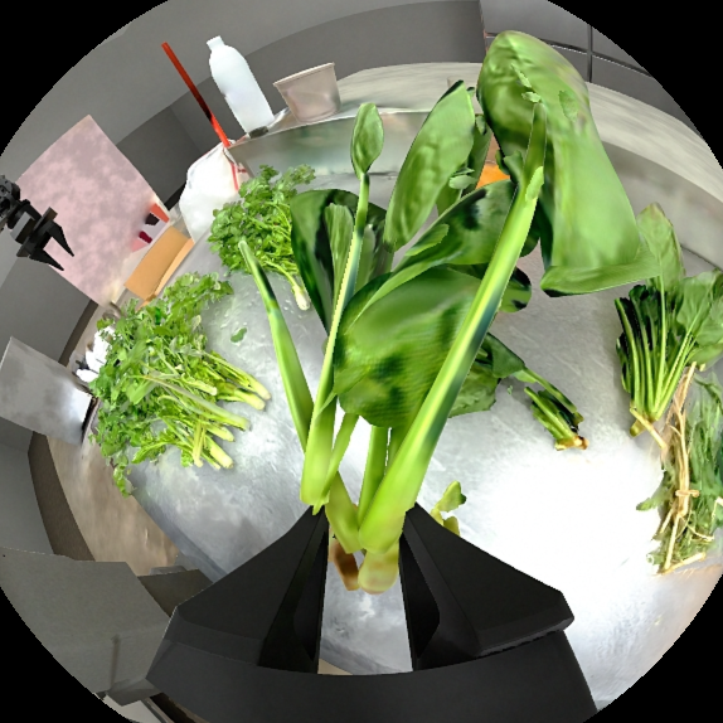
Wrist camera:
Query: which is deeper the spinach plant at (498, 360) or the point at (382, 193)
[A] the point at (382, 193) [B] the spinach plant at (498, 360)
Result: [A] the point at (382, 193)
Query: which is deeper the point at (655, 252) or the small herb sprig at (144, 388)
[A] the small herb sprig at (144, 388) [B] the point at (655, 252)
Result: [A] the small herb sprig at (144, 388)
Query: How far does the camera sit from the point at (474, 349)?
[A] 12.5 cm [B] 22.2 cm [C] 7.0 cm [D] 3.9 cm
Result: [C] 7.0 cm
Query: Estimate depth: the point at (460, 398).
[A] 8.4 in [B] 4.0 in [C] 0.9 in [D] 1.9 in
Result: [A] 8.4 in
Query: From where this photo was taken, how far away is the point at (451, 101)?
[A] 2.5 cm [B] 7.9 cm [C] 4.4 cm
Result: [B] 7.9 cm
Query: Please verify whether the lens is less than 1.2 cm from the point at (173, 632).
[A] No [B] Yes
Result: [A] No
